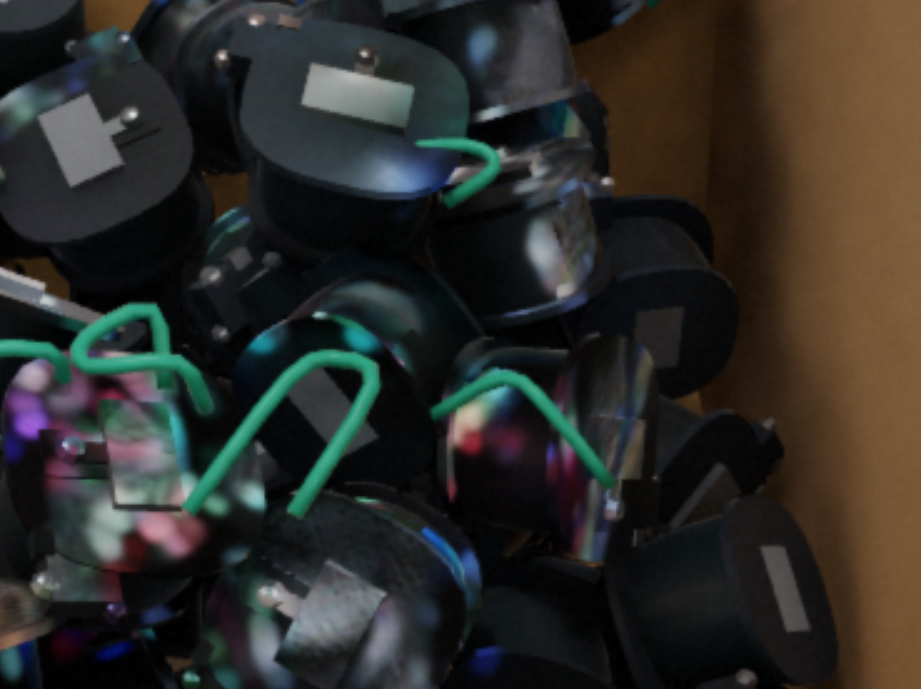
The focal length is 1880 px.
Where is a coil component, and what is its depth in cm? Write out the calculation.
Pixel: (343, 166)
Edges: (252, 151), (468, 104)
Size in the image = sqrt((468 - 252)**2 + (151 - 104)**2) = 221 px
True size ~ 3.6 cm
Distance from the camera = focal length * true size / size in the image = 1880 * 3.6 / 221 = 30.6 cm
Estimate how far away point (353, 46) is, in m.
0.30
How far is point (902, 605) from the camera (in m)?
0.27
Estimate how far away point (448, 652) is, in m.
0.26
